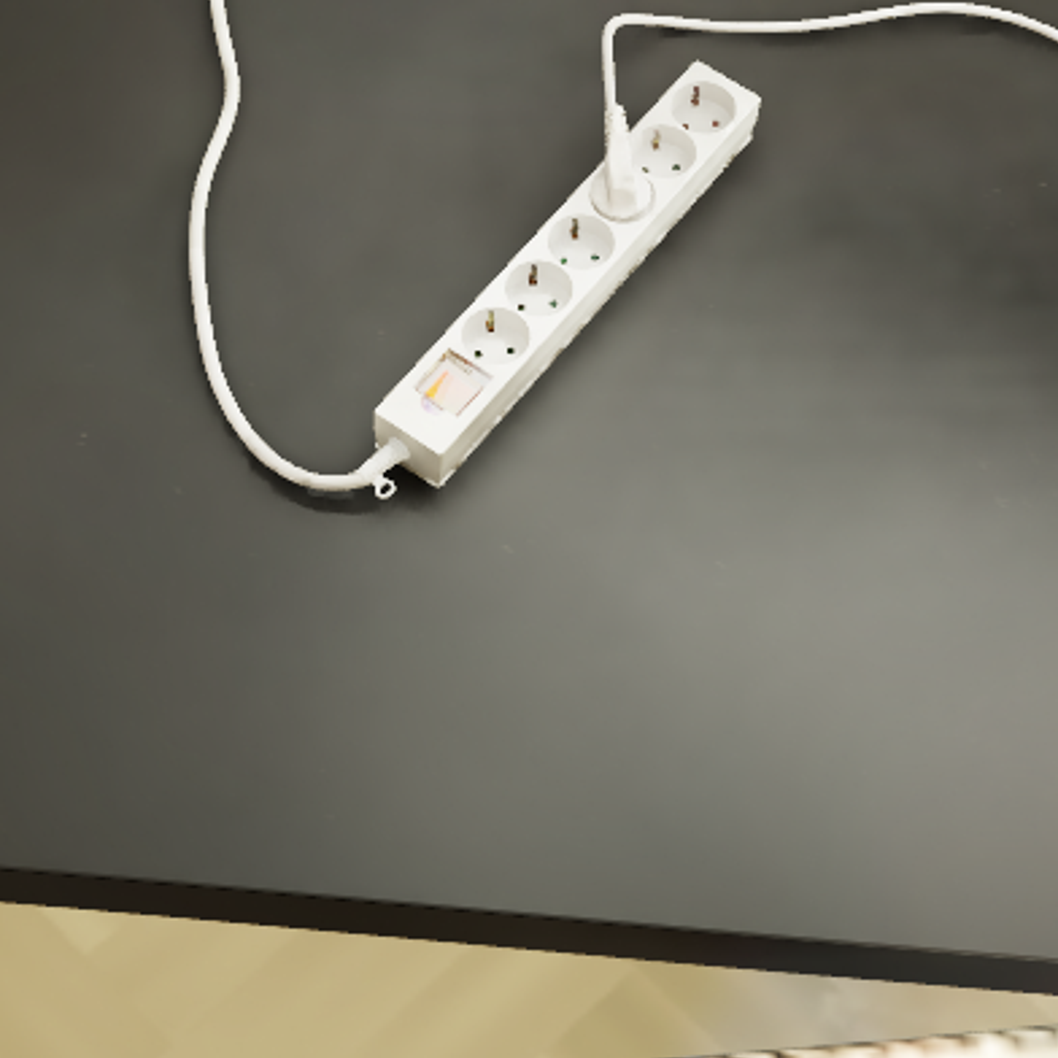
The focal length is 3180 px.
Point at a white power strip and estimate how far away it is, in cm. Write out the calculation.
Pixel: (670, 147)
Opposite edges: (521, 253), (590, 316)
Apparent span = √((590 - 521)² + (316 - 253)²) = 93 px
Actual span ≈ 5.6 cm
Depth = focal length · actual span / apparent span = 3180 · 5.6 / 93 = 191.5 cm
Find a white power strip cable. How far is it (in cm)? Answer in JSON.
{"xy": [195, 246], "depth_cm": 188.2}
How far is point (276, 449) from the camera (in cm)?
182.8
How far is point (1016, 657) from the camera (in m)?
1.767
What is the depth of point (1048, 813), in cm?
171.8
